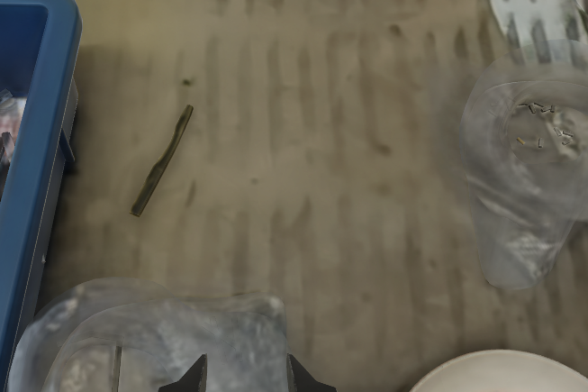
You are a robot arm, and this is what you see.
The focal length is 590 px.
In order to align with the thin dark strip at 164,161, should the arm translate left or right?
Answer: Left.
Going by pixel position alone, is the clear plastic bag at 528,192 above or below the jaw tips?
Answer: Above.
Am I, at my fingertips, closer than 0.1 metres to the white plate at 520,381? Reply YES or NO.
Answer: NO.
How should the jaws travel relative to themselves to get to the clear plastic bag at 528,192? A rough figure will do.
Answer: Right 0.14 metres, up 0.04 metres, forward 0.10 metres.
